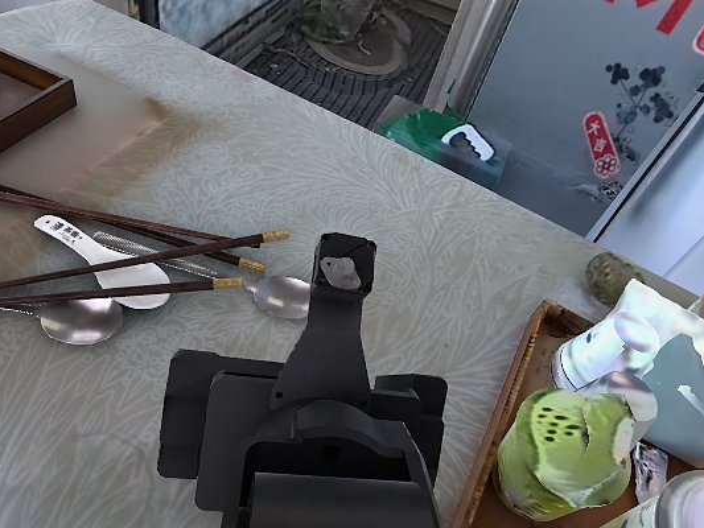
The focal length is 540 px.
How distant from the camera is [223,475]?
25.5cm

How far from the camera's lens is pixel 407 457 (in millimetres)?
210

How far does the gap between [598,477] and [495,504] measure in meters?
0.09

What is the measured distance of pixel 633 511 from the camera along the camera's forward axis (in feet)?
1.05

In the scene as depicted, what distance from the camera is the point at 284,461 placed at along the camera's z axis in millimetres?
206

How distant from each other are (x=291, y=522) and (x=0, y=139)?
47.4cm

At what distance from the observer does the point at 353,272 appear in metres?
0.23

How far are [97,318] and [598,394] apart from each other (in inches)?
14.17

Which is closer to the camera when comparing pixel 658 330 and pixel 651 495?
pixel 651 495

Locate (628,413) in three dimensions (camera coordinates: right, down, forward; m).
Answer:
(0.176, 0.096, 0.336)

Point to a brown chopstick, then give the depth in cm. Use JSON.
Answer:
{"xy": [3, 197], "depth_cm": 45.4}

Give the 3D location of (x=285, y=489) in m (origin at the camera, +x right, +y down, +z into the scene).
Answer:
(-0.021, 0.072, 0.173)

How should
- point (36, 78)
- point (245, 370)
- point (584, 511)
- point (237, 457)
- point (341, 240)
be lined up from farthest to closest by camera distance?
1. point (36, 78)
2. point (584, 511)
3. point (245, 370)
4. point (341, 240)
5. point (237, 457)

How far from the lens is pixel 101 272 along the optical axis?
16.75 inches

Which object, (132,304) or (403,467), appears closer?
(403,467)

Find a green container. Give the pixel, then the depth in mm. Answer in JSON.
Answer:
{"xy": [546, 463], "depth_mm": 321}

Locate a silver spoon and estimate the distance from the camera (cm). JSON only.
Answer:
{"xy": [58, 321], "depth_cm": 39.8}

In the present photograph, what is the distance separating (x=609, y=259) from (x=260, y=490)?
18.10 inches

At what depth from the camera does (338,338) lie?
250mm

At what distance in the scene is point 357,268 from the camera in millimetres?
239

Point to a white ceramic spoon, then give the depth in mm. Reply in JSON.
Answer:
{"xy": [54, 226], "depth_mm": 442}
